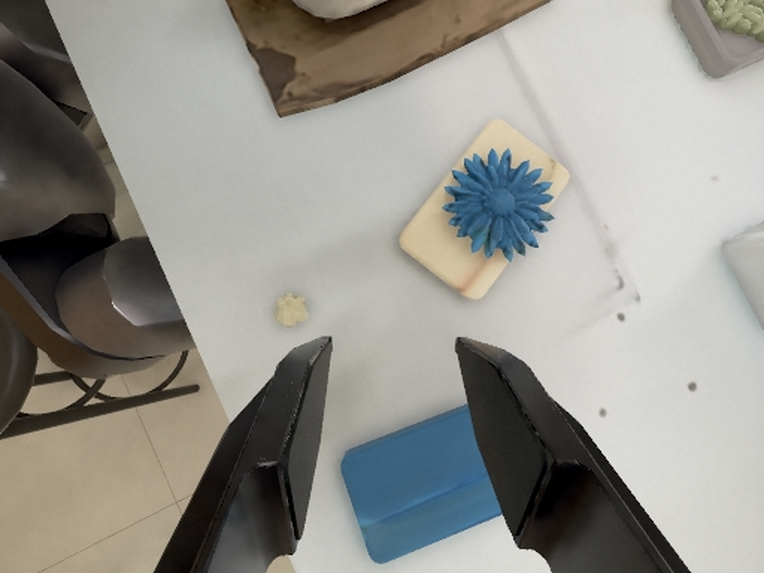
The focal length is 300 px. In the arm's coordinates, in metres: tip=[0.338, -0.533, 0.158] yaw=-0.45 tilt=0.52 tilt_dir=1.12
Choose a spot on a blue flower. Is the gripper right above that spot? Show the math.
Blue flower: pixel (494, 190)
Spot straight below the gripper: (385, 330)
Gap right in the picture ≈ 0.055 m
Gap up in the picture ≈ 0.072 m
Picture right, in the arm's axes = (cos(yaw), sin(yaw)) = (cos(-0.45), sin(-0.45)) = (0.900, -0.435)
Picture up, in the arm's axes = (-sin(yaw), cos(yaw)) = (0.435, 0.900)
Move = gap right × picture right + gap up × picture up = 0.055 × (0.900, -0.435) + 0.072 × (0.435, 0.900) = (0.081, 0.041) m
New position = tip + move = (0.338, -0.533) + (0.081, 0.041) = (0.419, -0.492) m
Length of the move = √(0.081² + 0.041²) = 0.091 m
Lined up (within 0.02 m)? 0.091 ≥ 0.02, so no
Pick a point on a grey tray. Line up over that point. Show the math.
Grey tray: pixel (709, 45)
Spot straight below the gripper: (385, 330)
Gap right in the picture ≈ 0.188 m
Gap up in the picture ≈ 0.166 m
Picture right, in the arm's axes = (cos(yaw), sin(yaw)) = (cos(-0.45), sin(-0.45)) = (0.900, -0.435)
Picture up, in the arm's axes = (-sin(yaw), cos(yaw)) = (0.435, 0.900)
Move = gap right × picture right + gap up × picture up = 0.188 × (0.900, -0.435) + 0.166 × (0.435, 0.900) = (0.241, 0.068) m
New position = tip + move = (0.338, -0.533) + (0.241, 0.068) = (0.579, -0.465) m
Length of the move = √(0.241² + 0.068²) = 0.250 m
Lined up before moving (within 0.02 m)? 0.250 ≥ 0.02, so no
